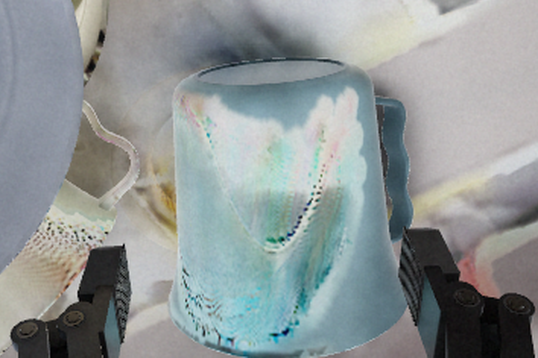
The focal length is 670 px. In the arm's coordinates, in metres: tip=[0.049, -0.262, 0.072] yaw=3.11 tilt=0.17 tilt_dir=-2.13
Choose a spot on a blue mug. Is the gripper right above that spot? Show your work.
Blue mug: at (250, 255)
Going straight down, the gripper lands at: (249, 198)
Error right in the image ~ 0.000 m
Error up in the image ~ -0.018 m
Image right, in the arm's axes = (cos(yaw), sin(yaw)) = (cos(3.11), sin(3.11)) = (-1.000, 0.032)
Image up, in the arm's axes = (-sin(yaw), cos(yaw)) = (-0.032, -1.000)
Move = error right * image right + error up * image up = 0.000 * (-1.000, 0.032) + (-0.018) * (-0.032, -1.000) = (0.001, 0.018) m
New position = tip + move = (0.049, -0.262) + (0.001, 0.018) = (0.050, -0.244) m
Distance to move = sqrt(0.001**2 + 0.018**2) = 0.018 m
Lined up (within 0.02 m)? 0.018 < 0.02, so yes
